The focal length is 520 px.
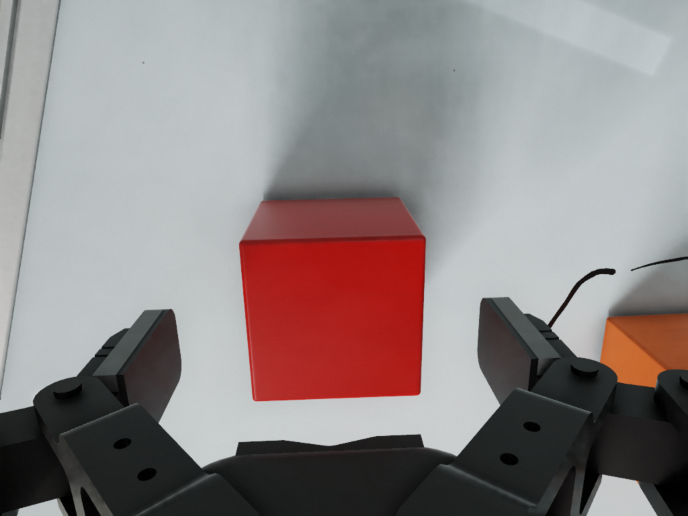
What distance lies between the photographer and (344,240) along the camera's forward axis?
13.8 cm

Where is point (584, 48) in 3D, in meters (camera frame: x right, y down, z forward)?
(0.080, -0.070, 0.172)

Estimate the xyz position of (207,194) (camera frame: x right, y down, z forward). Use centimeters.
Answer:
(-4.8, -2.2, 18.4)

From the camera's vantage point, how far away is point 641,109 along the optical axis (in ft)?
0.59

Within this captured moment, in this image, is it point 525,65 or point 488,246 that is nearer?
point 525,65

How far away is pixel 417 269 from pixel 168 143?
9.7 cm

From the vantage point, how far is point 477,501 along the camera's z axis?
62 millimetres

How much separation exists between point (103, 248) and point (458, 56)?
142 mm

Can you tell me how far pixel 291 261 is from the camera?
139 mm

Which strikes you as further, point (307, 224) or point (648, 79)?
point (648, 79)

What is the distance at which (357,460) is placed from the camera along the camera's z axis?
8.1 centimetres

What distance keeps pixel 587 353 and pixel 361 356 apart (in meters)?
0.11

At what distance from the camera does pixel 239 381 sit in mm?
209

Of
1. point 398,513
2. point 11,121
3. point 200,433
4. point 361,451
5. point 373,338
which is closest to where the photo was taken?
point 398,513

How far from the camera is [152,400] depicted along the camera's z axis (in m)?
0.12

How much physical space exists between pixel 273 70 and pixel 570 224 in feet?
0.39

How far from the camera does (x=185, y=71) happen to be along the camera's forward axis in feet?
0.56
